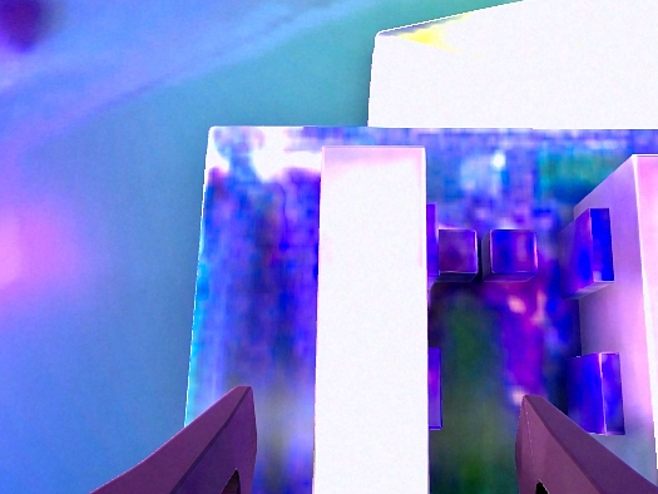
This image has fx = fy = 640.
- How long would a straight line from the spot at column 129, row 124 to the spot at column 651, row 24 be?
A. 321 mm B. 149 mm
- B. 149 mm
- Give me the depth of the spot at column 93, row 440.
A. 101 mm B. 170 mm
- B. 170 mm
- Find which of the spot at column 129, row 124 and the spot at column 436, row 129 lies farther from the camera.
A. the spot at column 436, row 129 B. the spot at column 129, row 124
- B. the spot at column 129, row 124
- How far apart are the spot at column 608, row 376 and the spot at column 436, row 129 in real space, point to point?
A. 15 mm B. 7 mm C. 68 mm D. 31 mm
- C. 68 mm
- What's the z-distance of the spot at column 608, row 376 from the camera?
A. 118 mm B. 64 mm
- A. 118 mm
